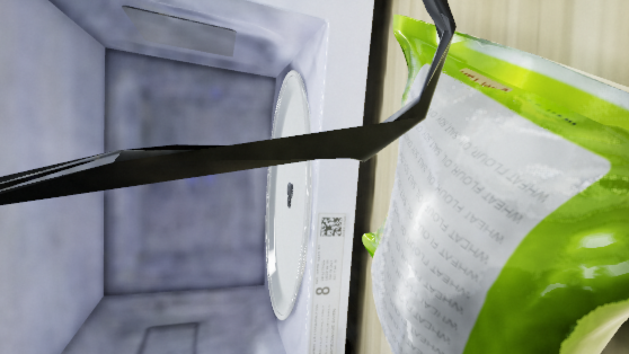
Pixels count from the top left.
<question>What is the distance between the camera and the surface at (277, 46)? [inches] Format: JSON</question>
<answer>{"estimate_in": 14.2}</answer>
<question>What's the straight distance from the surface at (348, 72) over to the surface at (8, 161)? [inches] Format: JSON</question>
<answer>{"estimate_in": 8.3}</answer>
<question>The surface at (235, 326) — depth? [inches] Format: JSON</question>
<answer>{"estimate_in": 17.2}</answer>
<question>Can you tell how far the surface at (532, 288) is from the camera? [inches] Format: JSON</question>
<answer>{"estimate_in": 3.0}</answer>
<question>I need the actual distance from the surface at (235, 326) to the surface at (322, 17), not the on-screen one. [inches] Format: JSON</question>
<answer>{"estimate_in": 13.1}</answer>
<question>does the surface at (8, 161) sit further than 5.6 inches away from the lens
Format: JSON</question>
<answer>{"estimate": true}</answer>
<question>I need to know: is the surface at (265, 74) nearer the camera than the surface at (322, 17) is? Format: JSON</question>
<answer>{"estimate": false}</answer>
